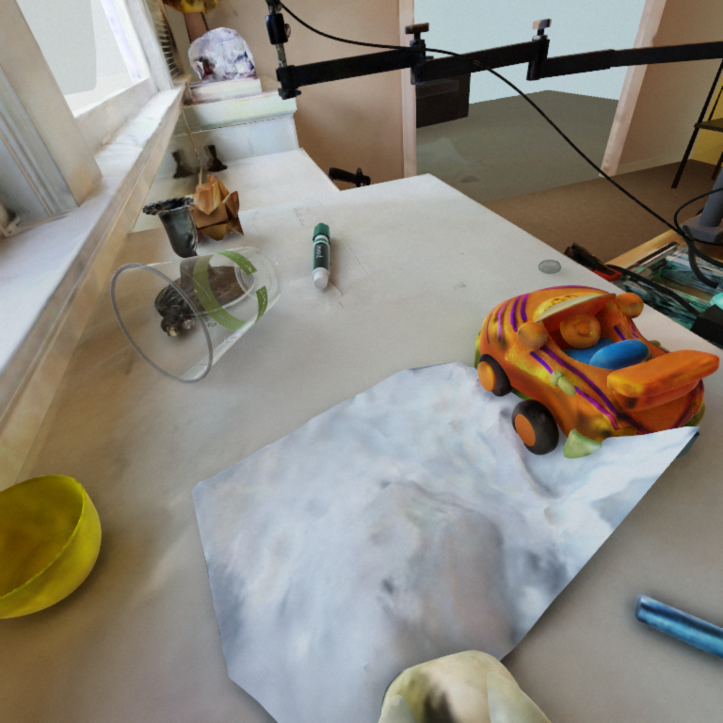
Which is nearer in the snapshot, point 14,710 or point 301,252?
point 14,710

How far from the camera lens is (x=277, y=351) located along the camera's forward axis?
12.26 inches

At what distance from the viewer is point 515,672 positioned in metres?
0.148

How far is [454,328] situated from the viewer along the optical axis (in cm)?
31.1

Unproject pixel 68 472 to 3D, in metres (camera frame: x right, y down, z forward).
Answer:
(-0.178, 0.067, 0.241)

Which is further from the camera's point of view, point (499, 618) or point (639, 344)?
point (639, 344)

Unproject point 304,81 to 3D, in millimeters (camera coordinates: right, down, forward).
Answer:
(-86, -425, 602)

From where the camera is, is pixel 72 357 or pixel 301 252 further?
pixel 301 252

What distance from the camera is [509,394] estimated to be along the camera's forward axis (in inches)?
9.33

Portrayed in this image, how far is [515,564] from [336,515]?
3.04 inches

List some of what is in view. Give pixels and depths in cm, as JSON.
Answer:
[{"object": "blue cylinder", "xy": [705, 639], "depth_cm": 14.3}, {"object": "green marker", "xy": [320, 267], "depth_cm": 37.5}, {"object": "white mottled sheet", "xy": [394, 575], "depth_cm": 14.7}, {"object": "clear cup", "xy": [171, 336], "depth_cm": 31.8}, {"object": "dark metal candle holder", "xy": [175, 210], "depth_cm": 32.6}, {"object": "orange toy car", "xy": [525, 348], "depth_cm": 21.2}]

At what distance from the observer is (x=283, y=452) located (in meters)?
0.233

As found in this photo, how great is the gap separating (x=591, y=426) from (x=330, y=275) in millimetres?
280

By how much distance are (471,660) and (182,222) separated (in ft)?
1.175

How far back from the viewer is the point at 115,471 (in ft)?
0.781

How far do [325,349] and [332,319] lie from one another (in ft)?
0.133

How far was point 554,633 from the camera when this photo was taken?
0.511ft

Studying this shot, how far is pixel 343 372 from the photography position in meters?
0.285
